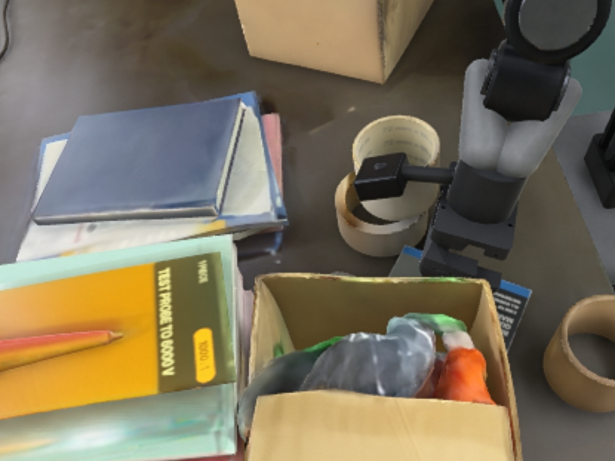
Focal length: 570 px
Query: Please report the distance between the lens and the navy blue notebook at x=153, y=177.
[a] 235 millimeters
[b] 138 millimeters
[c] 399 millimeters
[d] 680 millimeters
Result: [d]
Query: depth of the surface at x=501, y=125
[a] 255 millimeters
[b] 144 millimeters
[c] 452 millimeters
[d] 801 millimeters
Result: [c]
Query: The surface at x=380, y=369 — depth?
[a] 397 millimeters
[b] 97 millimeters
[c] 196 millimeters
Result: [a]
